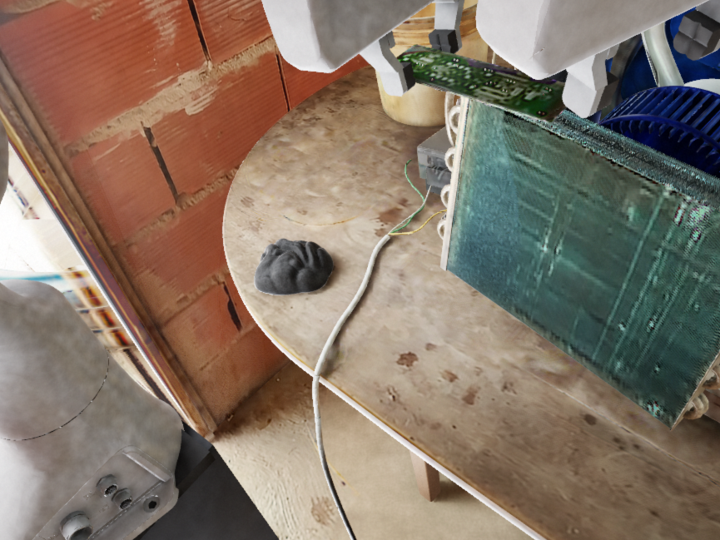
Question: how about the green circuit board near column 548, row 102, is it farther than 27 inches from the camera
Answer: no

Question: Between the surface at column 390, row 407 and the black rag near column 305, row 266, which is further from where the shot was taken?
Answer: the black rag near column 305, row 266

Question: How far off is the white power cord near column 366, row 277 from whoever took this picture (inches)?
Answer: 29.5 inches

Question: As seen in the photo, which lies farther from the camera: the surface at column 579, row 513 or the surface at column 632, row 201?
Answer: the surface at column 579, row 513

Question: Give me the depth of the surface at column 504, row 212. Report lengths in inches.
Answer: 21.7 inches

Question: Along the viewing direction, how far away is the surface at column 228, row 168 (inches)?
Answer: 48.0 inches

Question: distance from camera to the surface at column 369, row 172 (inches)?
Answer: 36.0 inches

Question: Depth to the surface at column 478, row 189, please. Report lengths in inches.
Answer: 22.2 inches

